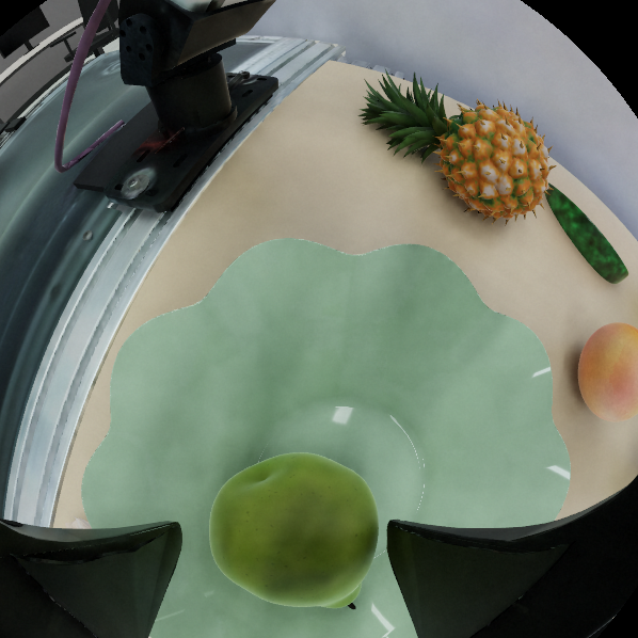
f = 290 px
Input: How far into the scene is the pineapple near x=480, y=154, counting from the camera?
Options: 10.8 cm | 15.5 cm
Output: 15.5 cm
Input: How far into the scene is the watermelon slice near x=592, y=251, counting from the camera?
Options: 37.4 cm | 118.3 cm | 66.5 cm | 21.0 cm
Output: 21.0 cm
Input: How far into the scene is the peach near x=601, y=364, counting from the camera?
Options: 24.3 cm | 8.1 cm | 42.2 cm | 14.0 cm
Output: 14.0 cm
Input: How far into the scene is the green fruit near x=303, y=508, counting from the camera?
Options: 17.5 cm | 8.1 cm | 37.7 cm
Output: 8.1 cm
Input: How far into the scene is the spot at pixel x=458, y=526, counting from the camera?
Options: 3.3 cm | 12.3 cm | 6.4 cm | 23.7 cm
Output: 12.3 cm
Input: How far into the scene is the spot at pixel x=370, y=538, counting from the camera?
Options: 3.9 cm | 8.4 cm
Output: 8.4 cm
